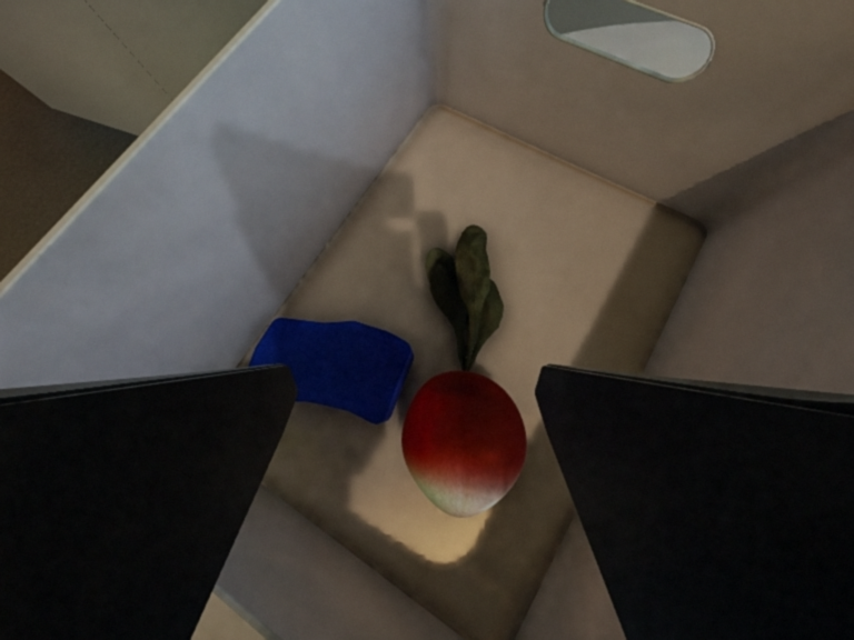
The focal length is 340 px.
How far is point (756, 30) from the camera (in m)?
0.176
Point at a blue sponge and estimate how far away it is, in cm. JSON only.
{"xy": [360, 379], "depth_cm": 23.6}
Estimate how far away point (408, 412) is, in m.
0.215
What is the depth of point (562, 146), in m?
0.294
